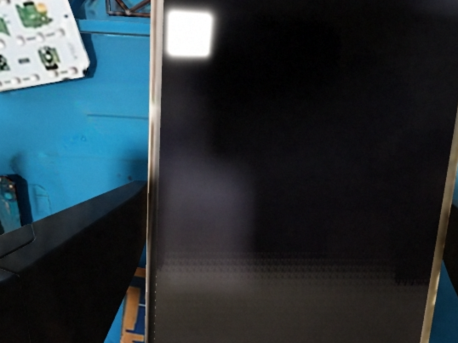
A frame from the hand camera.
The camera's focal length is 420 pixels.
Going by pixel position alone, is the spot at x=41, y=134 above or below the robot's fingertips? above
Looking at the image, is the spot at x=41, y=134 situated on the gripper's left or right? left
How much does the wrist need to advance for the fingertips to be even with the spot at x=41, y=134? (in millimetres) approx. 82 mm
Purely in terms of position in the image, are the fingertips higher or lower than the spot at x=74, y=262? higher
